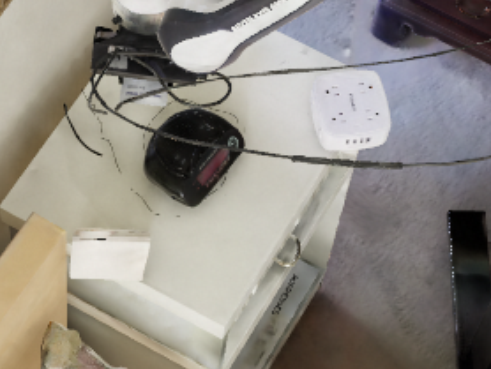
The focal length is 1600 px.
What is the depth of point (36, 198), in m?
2.23
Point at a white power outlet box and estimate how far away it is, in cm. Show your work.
Position in the image: (338, 124)
Edge pixels: (350, 70), (350, 150)
Span in pixels = 150 - 70 = 80 px
Actual span ≈ 11.6 cm
Depth = focal length · actual span / span in pixels = 1600 · 11.6 / 80 = 232.0 cm
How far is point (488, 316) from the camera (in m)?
2.62
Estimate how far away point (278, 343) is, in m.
2.79
